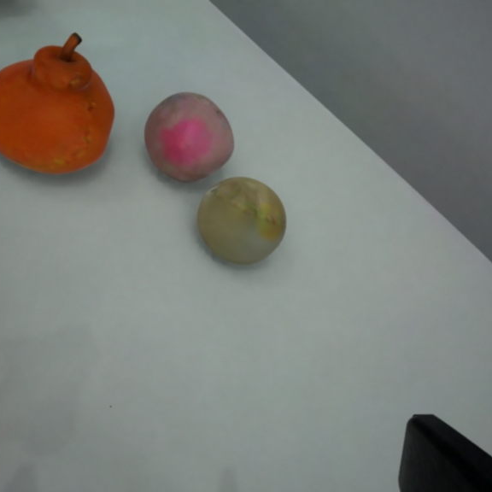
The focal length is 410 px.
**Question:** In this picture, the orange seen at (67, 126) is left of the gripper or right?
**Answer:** left

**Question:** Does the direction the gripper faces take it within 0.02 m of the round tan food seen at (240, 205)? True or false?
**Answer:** false

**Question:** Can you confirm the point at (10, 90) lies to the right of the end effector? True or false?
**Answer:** false

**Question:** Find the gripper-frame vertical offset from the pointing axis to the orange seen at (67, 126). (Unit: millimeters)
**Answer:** up by 75

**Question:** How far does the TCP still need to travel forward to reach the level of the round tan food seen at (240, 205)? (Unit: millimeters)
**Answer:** 205

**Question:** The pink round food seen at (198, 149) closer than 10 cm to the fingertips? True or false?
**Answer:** false

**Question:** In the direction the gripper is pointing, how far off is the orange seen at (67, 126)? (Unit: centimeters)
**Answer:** 19.8

